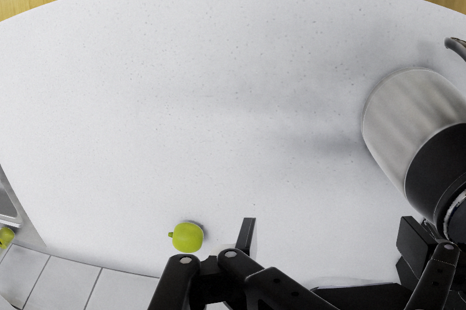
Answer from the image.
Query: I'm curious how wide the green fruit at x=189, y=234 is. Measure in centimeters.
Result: 5.9 cm wide.
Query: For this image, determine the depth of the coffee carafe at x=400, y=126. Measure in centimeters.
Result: Close to 26.3 cm.
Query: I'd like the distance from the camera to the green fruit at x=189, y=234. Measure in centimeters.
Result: Its depth is about 46.2 cm.
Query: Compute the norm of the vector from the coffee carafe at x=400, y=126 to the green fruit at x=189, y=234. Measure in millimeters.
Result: approx 372 mm
